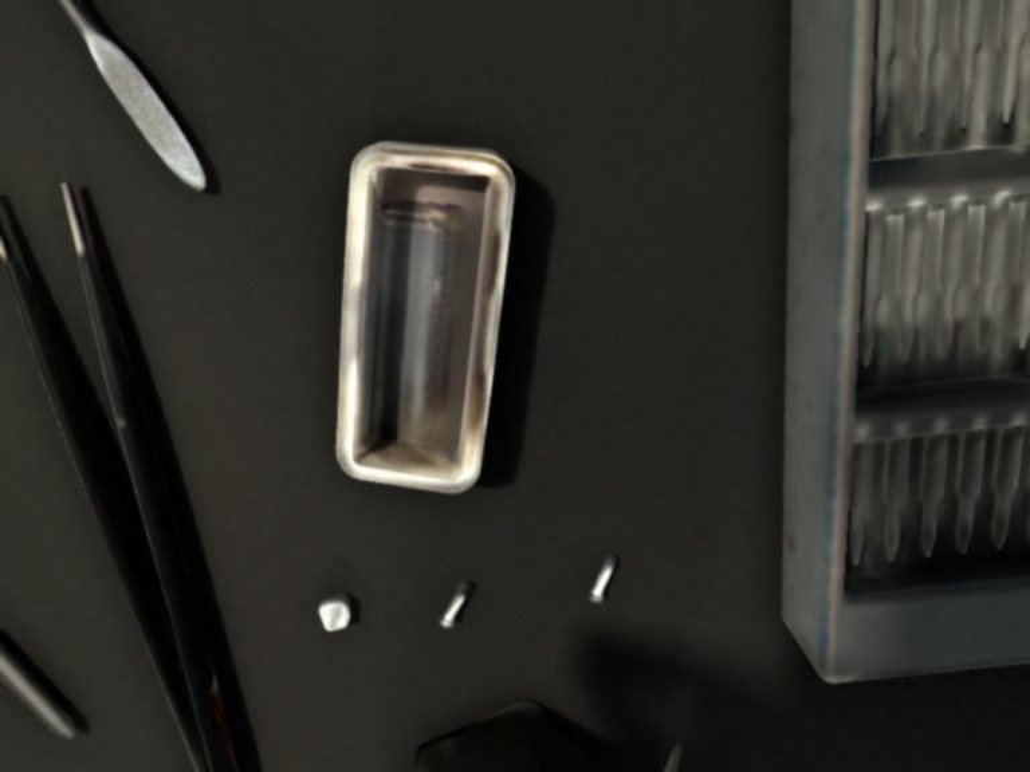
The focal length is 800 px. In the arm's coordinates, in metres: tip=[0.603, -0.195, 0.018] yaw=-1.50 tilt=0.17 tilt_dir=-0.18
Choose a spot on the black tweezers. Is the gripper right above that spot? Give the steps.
Black tweezers: at (204, 747)
Where the gripper would land: (485, 525)
Offset right in the picture ≈ -0.059 m
Offset up in the picture ≈ -0.050 m
Picture right, in the arm's axes = (cos(yaw), sin(yaw)) = (cos(-1.50), sin(-1.50)) = (0.071, -0.997)
Picture up, in the arm's axes = (-sin(yaw), cos(yaw)) = (0.997, 0.071)
Move = offset right × picture right + offset up × picture up = -0.059 × (0.071, -0.997) + (-0.050) × (0.997, 0.071) = (-0.054, 0.055) m
Goal = tip + move = (0.603, -0.195) + (-0.054, 0.055) = (0.549, -0.140) m
Length of the move = √((-0.054)² + 0.055²) = 0.077 m
Lined up (within 0.02 m)? 0.077 ≥ 0.02, so no
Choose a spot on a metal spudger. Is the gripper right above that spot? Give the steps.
Metal spudger: at (161, 132)
Where the gripper would land: (485, 525)
Offset right in the picture ≈ -0.060 m
Offset up in the picture ≈ 0.077 m
Picture right, in the arm's axes = (cos(yaw), sin(yaw)) = (cos(-1.50), sin(-1.50)) = (0.071, -0.997)
Picture up, in the arm's axes = (-sin(yaw), cos(yaw)) = (0.997, 0.071)
Move = offset right × picture right + offset up × picture up = -0.060 × (0.071, -0.997) + 0.077 × (0.997, 0.071) = (0.073, 0.065) m
Goal = tip + move = (0.603, -0.195) + (0.073, 0.065) = (0.676, -0.130) m
Length of the move = √(0.073² + 0.065²) = 0.098 m
Lined up (within 0.02 m)? 0.098 ≥ 0.02, so no
